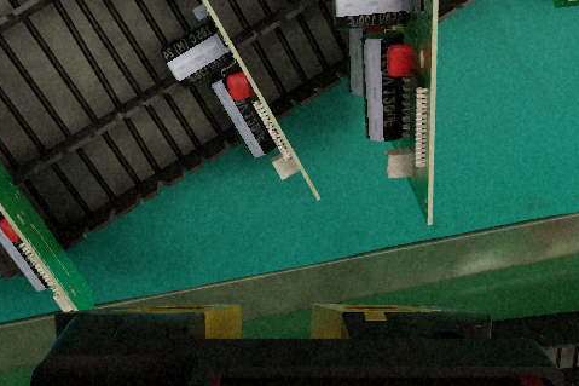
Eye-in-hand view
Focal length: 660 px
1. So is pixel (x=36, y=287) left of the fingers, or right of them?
left
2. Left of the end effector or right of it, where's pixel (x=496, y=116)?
right
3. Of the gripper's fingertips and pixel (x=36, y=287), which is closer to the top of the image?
pixel (x=36, y=287)
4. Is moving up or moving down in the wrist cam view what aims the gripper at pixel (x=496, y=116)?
up
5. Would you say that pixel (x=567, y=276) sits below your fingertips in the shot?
no
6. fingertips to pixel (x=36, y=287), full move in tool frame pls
11.1 cm left; 3.6 cm down; 12.1 cm forward
